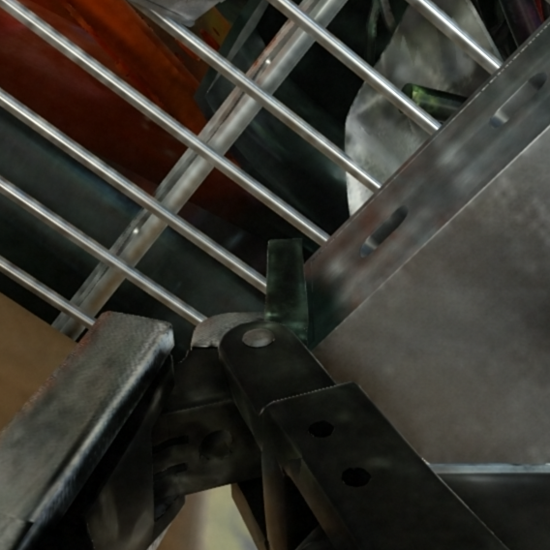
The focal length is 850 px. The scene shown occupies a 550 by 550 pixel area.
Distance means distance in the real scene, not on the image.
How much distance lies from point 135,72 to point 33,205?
5.36 inches

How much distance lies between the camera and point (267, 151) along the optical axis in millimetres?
318

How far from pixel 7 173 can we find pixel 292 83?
15.9 cm

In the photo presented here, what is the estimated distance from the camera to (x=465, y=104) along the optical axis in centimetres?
16.0

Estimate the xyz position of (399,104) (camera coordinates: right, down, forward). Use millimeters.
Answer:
(30, -41, 206)

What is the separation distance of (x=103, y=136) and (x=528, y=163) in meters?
0.22

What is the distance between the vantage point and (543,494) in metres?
0.10

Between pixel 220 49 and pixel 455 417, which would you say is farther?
pixel 220 49

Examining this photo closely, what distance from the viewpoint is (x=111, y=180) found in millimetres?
215

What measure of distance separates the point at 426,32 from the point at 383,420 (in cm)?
23.9

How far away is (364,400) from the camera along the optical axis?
0.10m

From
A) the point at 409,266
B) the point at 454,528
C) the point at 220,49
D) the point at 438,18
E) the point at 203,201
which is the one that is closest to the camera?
the point at 454,528

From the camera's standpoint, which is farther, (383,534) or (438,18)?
(438,18)

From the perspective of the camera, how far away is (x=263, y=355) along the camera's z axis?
119mm

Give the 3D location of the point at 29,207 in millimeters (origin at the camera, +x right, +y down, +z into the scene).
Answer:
(-64, -18, 219)

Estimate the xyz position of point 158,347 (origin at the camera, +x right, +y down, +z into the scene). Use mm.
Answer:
(-16, 10, 113)

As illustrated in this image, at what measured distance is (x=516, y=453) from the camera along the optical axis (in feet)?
0.50

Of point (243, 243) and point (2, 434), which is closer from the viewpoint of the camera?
point (2, 434)

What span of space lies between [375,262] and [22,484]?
76 mm

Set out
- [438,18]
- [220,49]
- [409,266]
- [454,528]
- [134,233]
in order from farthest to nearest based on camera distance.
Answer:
[220,49] > [134,233] > [438,18] > [409,266] > [454,528]

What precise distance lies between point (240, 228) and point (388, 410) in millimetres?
163

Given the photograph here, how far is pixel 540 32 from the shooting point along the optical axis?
15.3 cm

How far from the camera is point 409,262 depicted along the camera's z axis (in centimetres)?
13.5
